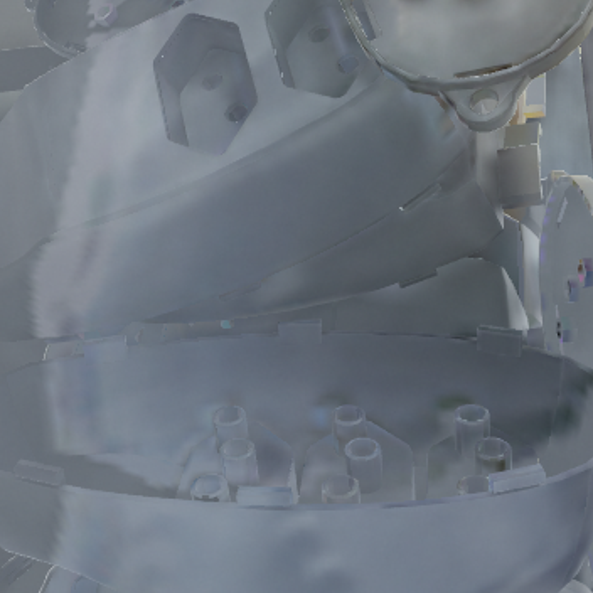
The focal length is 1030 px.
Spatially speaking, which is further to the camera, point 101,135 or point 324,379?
point 324,379

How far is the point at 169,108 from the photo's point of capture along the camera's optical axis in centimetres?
20.4

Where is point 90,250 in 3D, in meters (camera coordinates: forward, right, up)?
(0.197, -0.039, 0.009)

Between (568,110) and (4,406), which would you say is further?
(568,110)

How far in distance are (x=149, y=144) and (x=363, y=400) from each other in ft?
0.239

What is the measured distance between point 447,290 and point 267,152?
0.073 m

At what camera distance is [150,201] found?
18.9 centimetres

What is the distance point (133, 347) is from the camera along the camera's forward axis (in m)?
0.222

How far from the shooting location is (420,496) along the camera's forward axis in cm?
21.8

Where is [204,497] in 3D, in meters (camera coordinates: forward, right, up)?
(0.193, -0.017, -0.037)

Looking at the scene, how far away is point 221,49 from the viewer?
21.6 cm

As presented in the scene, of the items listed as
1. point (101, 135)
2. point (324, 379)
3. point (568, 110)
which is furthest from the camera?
point (568, 110)

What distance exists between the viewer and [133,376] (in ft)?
0.736

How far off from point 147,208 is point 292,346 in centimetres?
4.9

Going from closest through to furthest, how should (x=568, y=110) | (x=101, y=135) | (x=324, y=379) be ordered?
(x=101, y=135) < (x=324, y=379) < (x=568, y=110)

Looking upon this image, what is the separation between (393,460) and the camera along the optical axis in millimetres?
209

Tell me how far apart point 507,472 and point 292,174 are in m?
0.065

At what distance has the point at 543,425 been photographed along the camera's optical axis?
21.3 cm

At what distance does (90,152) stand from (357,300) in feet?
0.239

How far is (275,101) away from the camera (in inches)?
7.41

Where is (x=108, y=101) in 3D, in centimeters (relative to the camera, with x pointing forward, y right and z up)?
(20.4, -3.8, 3.9)

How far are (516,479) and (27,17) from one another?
1.065 ft
